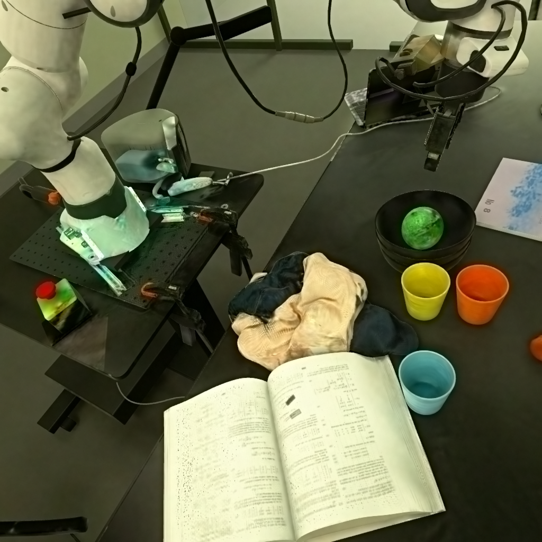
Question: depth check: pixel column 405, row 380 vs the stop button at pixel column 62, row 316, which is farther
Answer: The stop button at pixel column 62, row 316

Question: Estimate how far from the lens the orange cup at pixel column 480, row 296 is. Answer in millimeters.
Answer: 776 millimetres

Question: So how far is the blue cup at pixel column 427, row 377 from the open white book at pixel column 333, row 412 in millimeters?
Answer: 165 millimetres

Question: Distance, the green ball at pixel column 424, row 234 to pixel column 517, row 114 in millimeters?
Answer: 558 millimetres

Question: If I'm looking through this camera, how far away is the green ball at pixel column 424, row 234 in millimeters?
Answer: 782 millimetres

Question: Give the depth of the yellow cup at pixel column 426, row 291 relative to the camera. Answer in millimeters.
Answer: 801 millimetres

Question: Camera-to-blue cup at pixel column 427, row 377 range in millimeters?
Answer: 696 millimetres

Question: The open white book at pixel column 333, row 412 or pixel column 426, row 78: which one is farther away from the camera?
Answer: Pixel column 426, row 78

